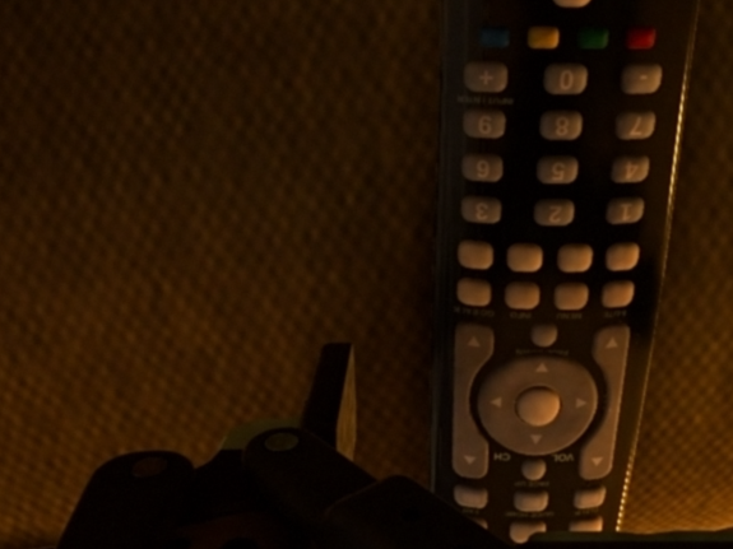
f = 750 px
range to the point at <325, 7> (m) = 0.179
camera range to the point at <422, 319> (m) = 0.182
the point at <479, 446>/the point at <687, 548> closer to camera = point at <687, 548>
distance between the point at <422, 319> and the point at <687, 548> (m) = 0.099
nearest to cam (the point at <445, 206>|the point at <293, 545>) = point at <293, 545>
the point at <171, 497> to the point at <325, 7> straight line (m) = 0.121
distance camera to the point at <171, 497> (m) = 0.102
